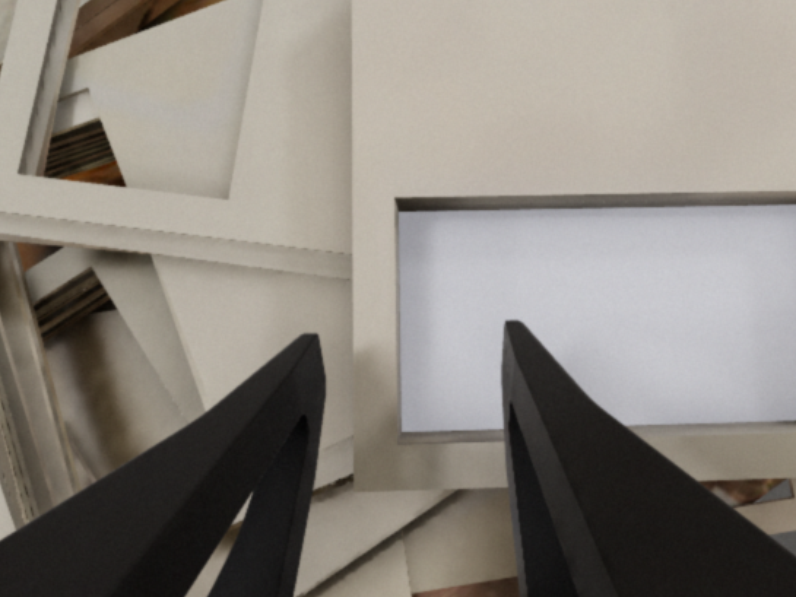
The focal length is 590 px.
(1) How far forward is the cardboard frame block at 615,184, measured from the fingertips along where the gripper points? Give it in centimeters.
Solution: Approximately 3.5 cm.
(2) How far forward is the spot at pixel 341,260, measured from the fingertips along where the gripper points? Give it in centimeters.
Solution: Approximately 3.9 cm.
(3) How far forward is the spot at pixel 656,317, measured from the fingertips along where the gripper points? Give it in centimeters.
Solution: Approximately 2.8 cm.
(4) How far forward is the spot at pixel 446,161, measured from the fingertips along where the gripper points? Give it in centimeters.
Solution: Approximately 3.7 cm.
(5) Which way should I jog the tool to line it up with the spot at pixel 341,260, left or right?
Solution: Left.
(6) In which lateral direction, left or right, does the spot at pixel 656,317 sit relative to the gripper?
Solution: Right.
